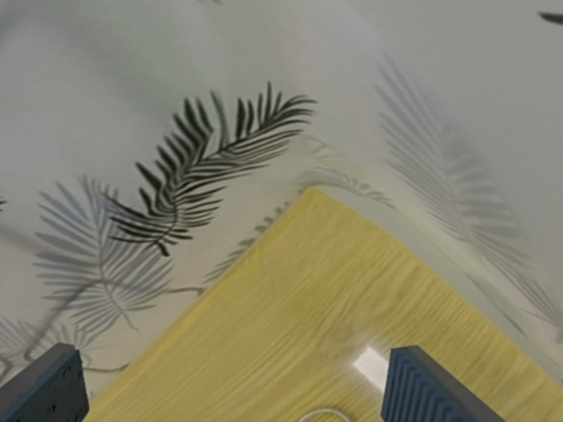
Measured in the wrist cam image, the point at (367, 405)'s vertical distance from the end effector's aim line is 17.6 centimetres down.
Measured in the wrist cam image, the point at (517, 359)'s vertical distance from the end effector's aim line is 11.8 centimetres down.
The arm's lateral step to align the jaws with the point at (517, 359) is 27.7 centimetres right.
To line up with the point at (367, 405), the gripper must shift right.
